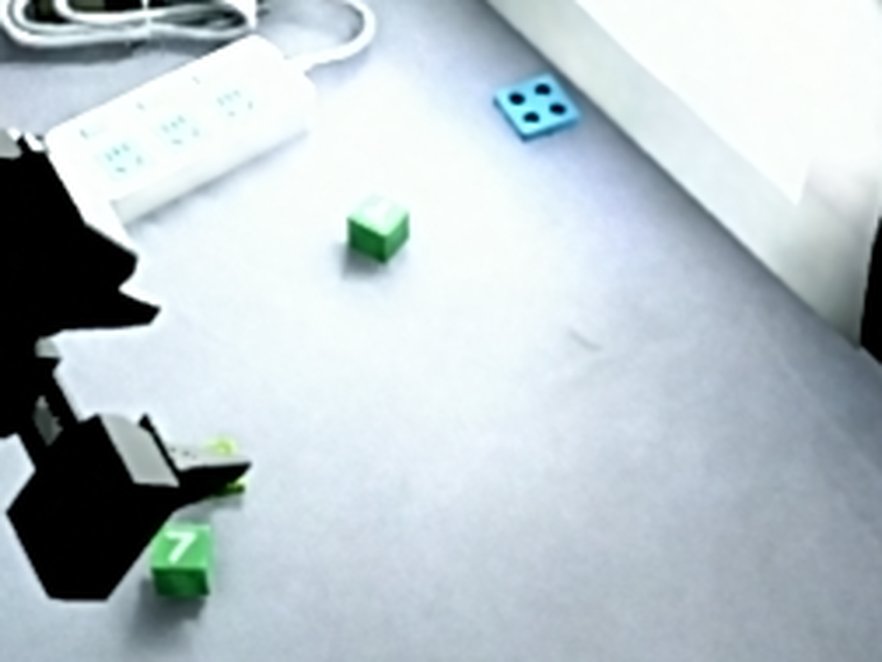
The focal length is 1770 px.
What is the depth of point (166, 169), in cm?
112.0
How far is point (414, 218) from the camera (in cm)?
116.3
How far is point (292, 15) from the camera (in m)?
1.26
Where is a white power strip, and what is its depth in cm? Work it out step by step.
Location: (232, 96)
Endpoints: (167, 77), (215, 178)
Apparent span = √((215 - 167)² + (178 - 77)²) = 112 px
Actual span ≈ 7.6 cm
Depth = focal length × actual span / apparent span = 1770 × 7.6 / 112 = 120.1 cm
